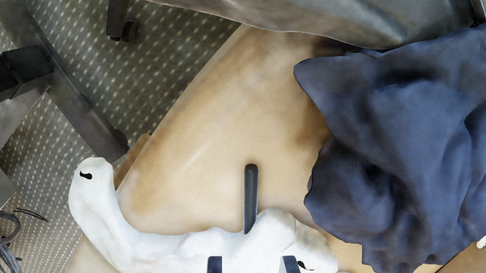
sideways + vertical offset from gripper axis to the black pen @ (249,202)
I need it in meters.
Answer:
0.006m right, 0.011m down
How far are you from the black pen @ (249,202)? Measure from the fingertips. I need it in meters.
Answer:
0.090m
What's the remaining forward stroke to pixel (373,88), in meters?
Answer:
0.026m
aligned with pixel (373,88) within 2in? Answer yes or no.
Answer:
no
